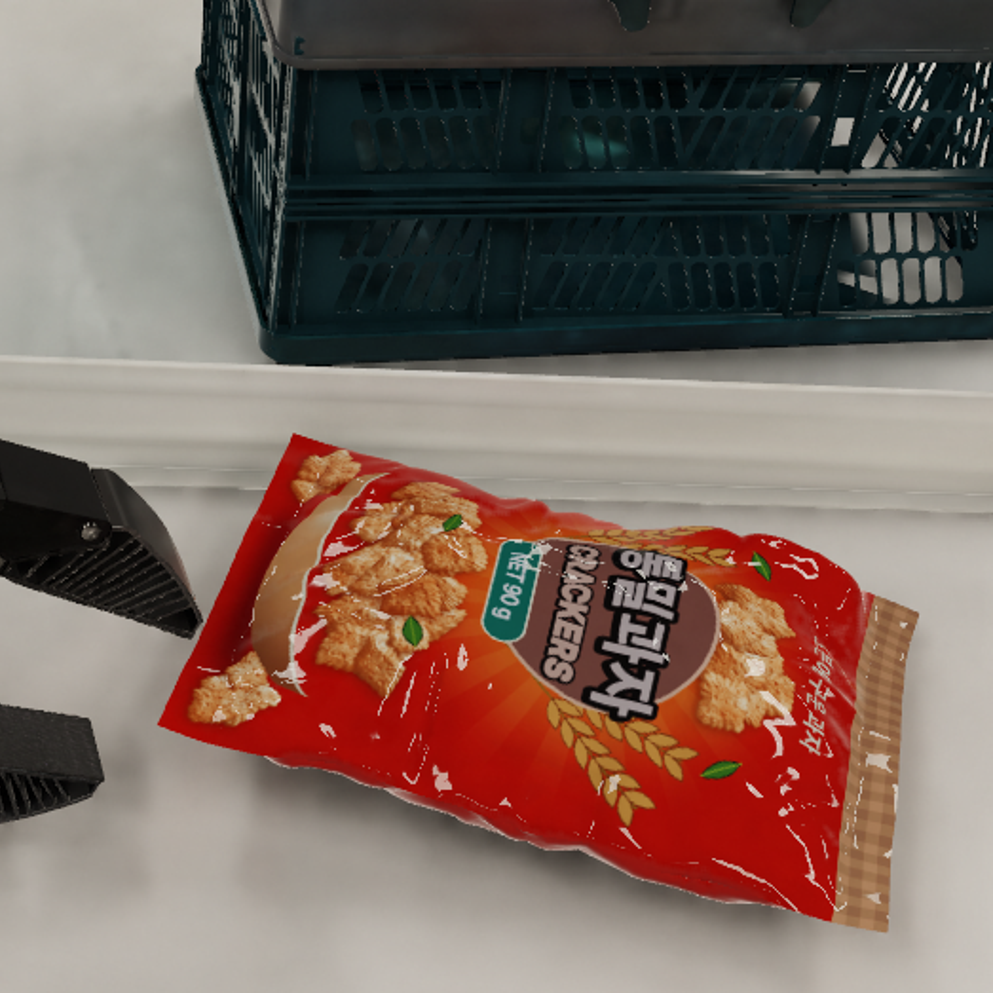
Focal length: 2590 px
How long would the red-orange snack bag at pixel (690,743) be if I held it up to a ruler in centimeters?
My estimate is 21.4 cm.
